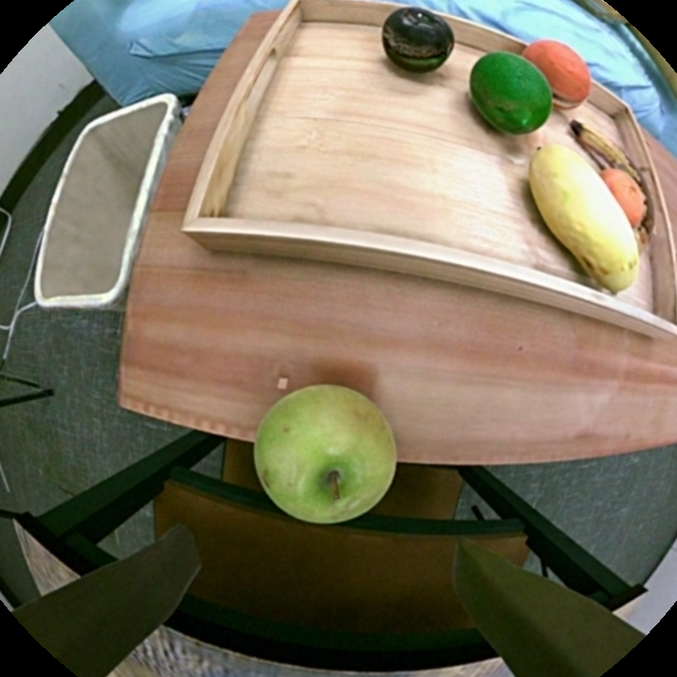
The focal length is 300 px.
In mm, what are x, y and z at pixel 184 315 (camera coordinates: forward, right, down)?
(177, -102, -15)

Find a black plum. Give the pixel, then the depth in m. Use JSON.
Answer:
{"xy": [413, 31], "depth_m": 0.128}

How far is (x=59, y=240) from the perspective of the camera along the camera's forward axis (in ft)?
0.977

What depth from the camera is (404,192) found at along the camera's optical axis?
175 mm

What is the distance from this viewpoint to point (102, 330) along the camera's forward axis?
26.02 inches

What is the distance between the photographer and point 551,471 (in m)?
0.647

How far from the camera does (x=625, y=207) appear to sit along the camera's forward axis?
14.0 cm

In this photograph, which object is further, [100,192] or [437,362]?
[100,192]

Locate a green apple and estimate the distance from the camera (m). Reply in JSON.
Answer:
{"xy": [316, 473], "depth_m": 0.113}

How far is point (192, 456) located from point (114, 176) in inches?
20.40

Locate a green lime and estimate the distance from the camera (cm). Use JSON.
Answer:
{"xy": [492, 84], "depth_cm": 13.3}

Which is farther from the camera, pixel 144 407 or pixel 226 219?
pixel 144 407

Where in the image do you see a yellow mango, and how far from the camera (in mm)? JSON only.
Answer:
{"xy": [584, 192], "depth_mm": 122}

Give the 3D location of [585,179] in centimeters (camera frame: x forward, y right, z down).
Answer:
(12.1, 15.6, -10.0)

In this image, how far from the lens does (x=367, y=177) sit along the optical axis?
6.91 inches

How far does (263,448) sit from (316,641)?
0.131 m

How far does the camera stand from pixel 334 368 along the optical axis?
17.6cm

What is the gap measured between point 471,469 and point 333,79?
576 mm

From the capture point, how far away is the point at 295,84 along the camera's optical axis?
0.586ft

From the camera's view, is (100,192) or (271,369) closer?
(271,369)

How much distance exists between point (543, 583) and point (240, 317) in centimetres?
18.8
